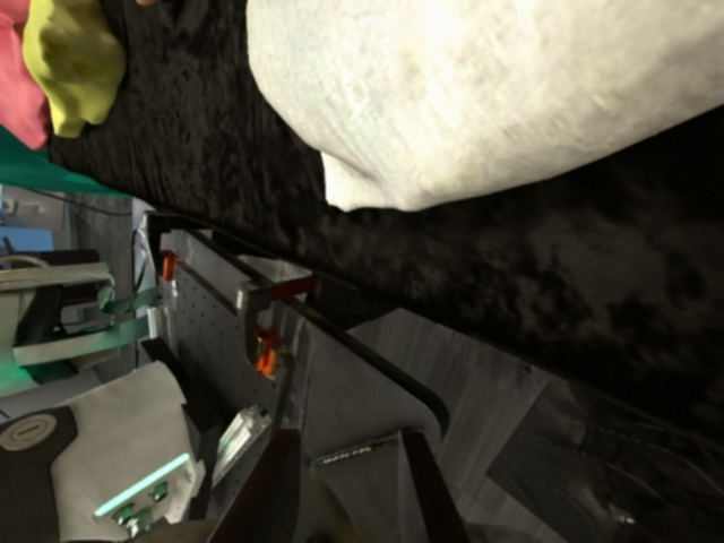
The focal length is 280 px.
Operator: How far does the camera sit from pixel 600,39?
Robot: 45 mm
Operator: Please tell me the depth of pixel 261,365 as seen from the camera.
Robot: 283 mm
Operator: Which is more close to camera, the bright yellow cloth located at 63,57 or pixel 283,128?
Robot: pixel 283,128
